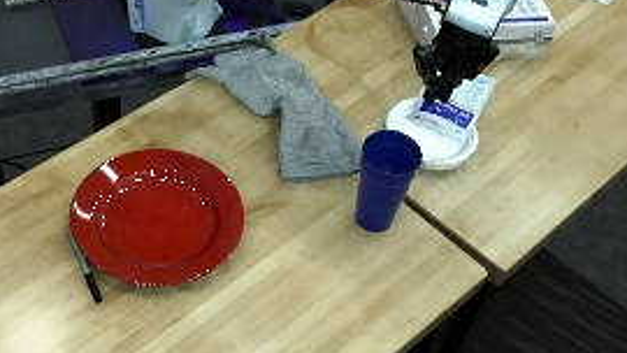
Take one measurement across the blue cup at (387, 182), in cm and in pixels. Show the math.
True size ≈ 16.0 cm
Edges: (382, 232), (394, 130)
Size in pixels = √((394 − 382)² + (232 − 130)²) = 103 px
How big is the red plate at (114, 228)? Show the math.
True size ≈ 25.8 cm
Edges: (69, 217), (243, 217)
Size in pixels = 243 − 69 = 174 px
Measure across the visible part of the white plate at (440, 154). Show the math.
True size ≈ 15.5 cm
Edges: (385, 116), (471, 157)
Size in pixels = √((471 − 385)² + (157 − 116)²) = 95 px
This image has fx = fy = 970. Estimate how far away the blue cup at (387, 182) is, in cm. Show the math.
Distance from the camera = focal length × true size ÷ size in pixels = 970 × 16.0 ÷ 103 = 150.7 cm
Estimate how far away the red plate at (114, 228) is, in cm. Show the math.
Distance from the camera = focal length × true size ÷ size in pixels = 970 × 25.8 ÷ 174 = 143.8 cm
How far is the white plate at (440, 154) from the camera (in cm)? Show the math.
Distance from the camera = focal length × true size ÷ size in pixels = 970 × 15.5 ÷ 95 = 158.3 cm
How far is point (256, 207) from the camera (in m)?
1.50
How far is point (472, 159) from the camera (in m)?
1.60
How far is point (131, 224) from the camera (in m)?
1.46
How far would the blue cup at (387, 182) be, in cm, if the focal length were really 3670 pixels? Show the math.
Distance from the camera = focal length × true size ÷ size in pixels = 3670 × 16.0 ÷ 103 = 570.1 cm
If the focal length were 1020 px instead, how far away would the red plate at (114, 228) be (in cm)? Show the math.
Distance from the camera = focal length × true size ÷ size in pixels = 1020 × 25.8 ÷ 174 = 151.2 cm
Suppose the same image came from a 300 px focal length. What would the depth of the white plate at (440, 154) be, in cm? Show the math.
Distance from the camera = focal length × true size ÷ size in pixels = 300 × 15.5 ÷ 95 = 48.9 cm
